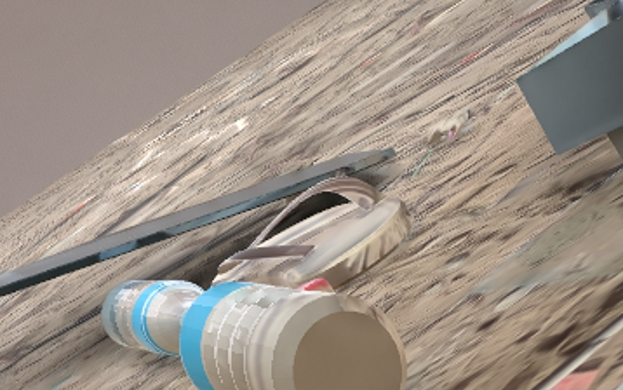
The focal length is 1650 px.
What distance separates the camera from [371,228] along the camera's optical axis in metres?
1.262

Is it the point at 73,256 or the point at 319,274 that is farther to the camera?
the point at 73,256

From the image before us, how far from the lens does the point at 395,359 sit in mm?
860

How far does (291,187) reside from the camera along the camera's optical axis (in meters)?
1.519

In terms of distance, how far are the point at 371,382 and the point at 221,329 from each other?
0.120 metres

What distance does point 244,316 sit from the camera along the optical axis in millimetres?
914

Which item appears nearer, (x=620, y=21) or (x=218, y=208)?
(x=620, y=21)

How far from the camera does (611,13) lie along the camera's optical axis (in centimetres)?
106.4

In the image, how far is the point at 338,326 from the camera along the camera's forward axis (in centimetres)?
84.5

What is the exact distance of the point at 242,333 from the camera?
90.6cm

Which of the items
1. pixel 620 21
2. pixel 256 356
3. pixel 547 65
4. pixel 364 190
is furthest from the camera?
pixel 364 190

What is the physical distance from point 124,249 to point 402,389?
0.707 metres

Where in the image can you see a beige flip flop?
[375,234]

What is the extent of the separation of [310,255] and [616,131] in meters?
0.388

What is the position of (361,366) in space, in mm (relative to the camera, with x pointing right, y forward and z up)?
(26, 851, -88)

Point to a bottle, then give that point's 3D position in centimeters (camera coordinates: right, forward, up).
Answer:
(340, 345), at (1.5, 84.5, -7.7)

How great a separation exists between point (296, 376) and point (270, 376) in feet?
0.053

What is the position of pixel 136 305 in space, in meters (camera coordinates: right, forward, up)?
(-0.143, 1.340, -0.090)

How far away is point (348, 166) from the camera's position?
151.9 centimetres
